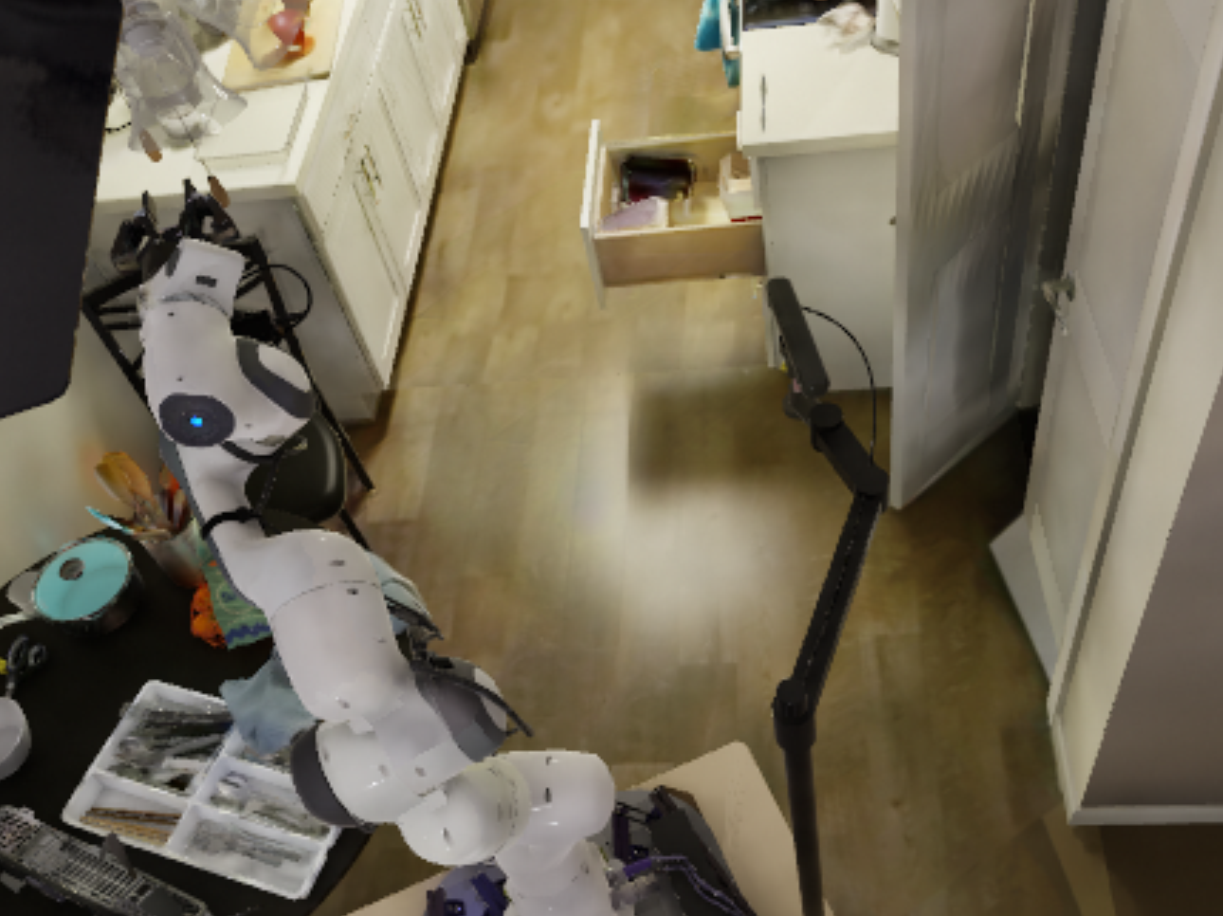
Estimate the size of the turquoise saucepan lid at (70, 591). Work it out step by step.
Real size ≈ 19.8 cm
Opposite edges: (43, 619), (118, 543)
Apparent size = √((118 − 43)² + (619 − 543)²) = 107 px
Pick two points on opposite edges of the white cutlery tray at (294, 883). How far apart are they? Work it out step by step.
Real size ≈ 22.9 cm
Opposite edges: (187, 864), (230, 734)
Apparent size = √((230 − 187)² + (864 − 734)²) = 137 px
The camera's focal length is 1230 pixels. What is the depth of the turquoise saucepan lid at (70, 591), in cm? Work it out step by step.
Distance = focal length × real size ÷ apparent size = 1230 × 19.8 ÷ 107 = 227.6 cm
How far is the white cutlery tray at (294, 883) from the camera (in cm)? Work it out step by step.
Distance = focal length × real size ÷ apparent size = 1230 × 22.9 ÷ 137 = 205.6 cm
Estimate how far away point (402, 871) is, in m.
2.823
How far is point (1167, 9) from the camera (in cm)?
179.5
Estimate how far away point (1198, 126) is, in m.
1.558
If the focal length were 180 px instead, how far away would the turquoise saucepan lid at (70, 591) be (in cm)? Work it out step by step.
Distance = focal length × real size ÷ apparent size = 180 × 19.8 ÷ 107 = 33.3 cm
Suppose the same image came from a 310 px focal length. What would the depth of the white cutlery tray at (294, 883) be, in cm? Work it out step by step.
Distance = focal length × real size ÷ apparent size = 310 × 22.9 ÷ 137 = 51.8 cm
